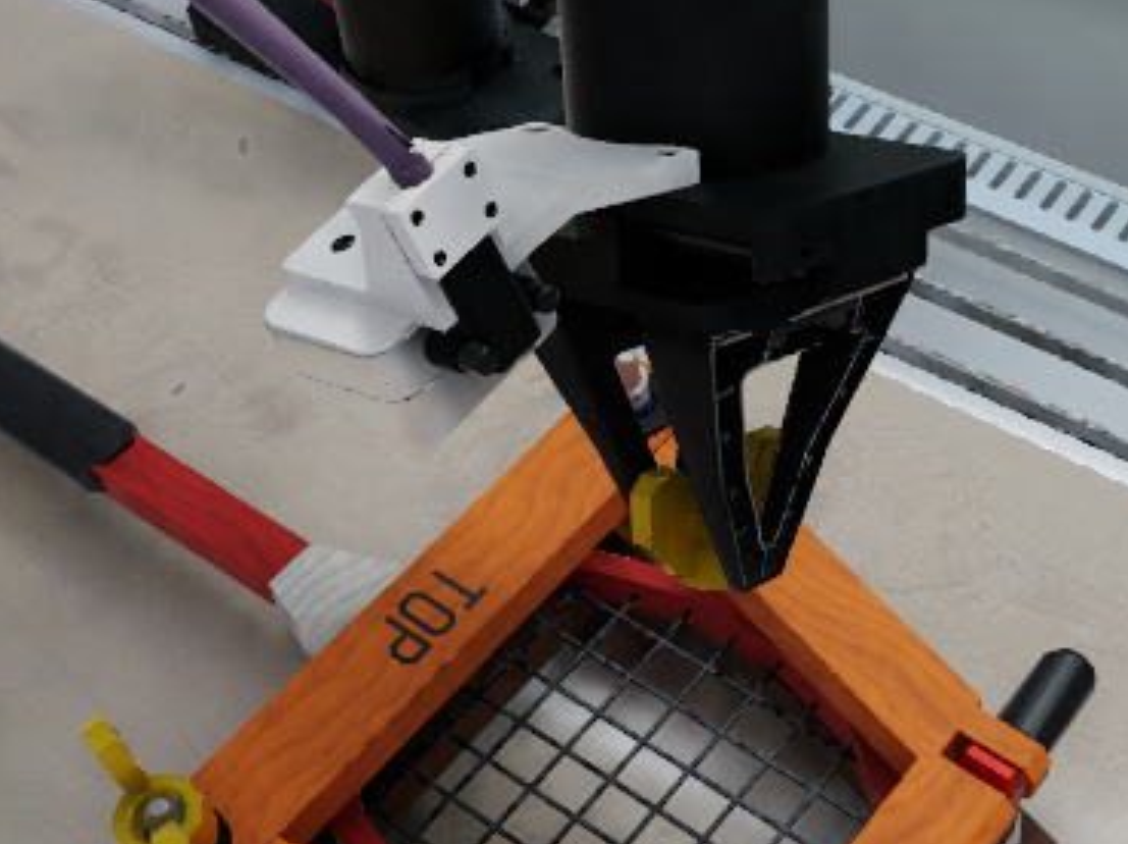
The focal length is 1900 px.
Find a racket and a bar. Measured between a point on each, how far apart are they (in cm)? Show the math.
Racket: at (729, 628), depth ≈ 55.0 cm
Bar: at (447, 603), depth ≈ 52.5 cm
Gap across the image ≈ 7.8 cm
Depth gap = 55.0 - 52.5 = 2.5 cm
Distance = sqrt(gap across the image^2 + depth gap^2) = sqrt(7.8^2 + 2.5^2) = 8.2 cm
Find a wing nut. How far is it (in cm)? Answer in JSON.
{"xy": [136, 784], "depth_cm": 46.5}
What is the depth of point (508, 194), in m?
0.368
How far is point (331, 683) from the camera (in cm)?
51.0
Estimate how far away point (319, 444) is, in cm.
63.9
